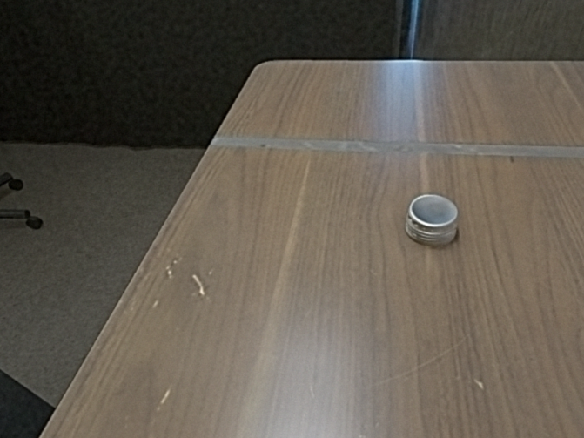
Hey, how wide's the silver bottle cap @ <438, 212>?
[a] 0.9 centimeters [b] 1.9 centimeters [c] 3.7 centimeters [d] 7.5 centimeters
c
